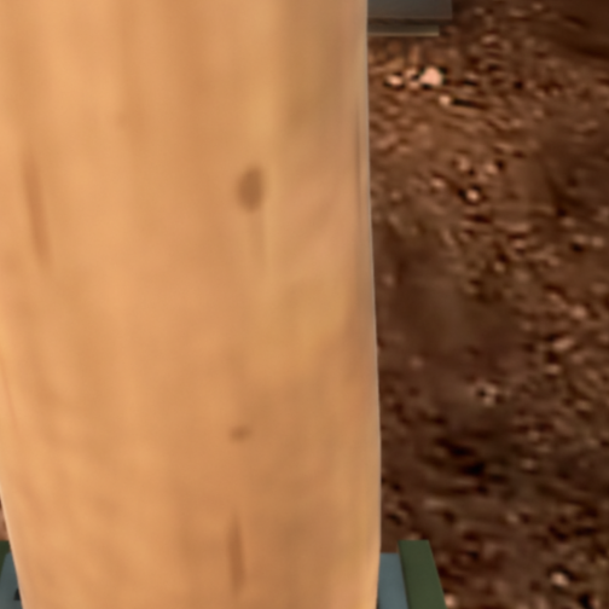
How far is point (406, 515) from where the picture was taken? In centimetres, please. 38.3 cm.
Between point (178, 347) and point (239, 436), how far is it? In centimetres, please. 1.1 cm.
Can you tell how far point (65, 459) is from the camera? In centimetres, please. 11.3 cm.
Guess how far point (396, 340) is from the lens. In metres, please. 0.407 m.
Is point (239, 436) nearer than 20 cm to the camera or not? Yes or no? Yes.
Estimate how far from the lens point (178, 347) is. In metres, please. 0.104 m.
